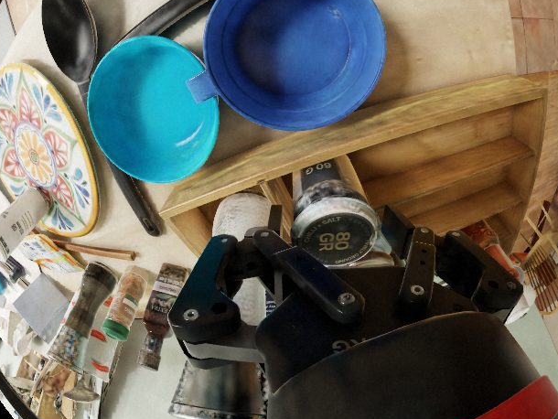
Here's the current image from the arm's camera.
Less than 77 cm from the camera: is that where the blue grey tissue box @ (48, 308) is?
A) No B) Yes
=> B) Yes
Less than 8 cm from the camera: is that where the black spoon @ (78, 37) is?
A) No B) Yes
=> A) No
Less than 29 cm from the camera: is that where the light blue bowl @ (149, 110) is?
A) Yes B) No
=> A) Yes
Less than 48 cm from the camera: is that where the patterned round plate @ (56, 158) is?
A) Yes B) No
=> A) Yes
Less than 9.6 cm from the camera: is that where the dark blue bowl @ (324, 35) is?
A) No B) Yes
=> A) No
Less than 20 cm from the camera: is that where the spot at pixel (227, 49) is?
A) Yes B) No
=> A) Yes
